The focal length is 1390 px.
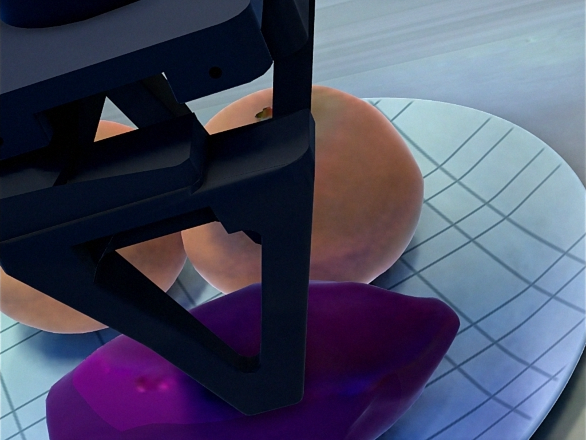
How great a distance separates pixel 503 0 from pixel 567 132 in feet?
0.367

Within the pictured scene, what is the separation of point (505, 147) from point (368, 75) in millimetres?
109

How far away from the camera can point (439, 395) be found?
1.235 feet

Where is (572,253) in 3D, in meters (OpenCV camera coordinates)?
(0.080, 0.010, 0.396)

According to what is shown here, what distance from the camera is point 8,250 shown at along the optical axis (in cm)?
27.3

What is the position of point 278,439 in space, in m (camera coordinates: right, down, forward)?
(-0.004, 0.054, 0.341)

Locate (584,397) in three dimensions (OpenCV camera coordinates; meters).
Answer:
(0.076, 0.046, 0.362)

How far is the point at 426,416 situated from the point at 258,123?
0.125m

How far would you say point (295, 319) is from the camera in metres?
0.300

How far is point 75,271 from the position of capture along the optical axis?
0.279 m

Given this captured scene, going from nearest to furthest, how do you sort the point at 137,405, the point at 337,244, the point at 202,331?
1. the point at 202,331
2. the point at 137,405
3. the point at 337,244

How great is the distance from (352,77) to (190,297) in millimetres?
137

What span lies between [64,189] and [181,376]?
3.66 inches

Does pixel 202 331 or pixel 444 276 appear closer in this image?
pixel 202 331

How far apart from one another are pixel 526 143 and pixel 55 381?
17.0cm

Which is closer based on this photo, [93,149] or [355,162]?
[93,149]

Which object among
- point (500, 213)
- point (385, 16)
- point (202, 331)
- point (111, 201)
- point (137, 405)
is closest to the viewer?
point (111, 201)

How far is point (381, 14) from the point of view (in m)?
0.590

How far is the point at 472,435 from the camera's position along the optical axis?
355 mm

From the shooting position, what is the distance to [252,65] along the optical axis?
10.15 inches

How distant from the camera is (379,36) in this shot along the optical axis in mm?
574

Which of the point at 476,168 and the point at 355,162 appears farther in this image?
the point at 476,168

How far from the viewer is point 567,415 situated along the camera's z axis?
35.9 cm
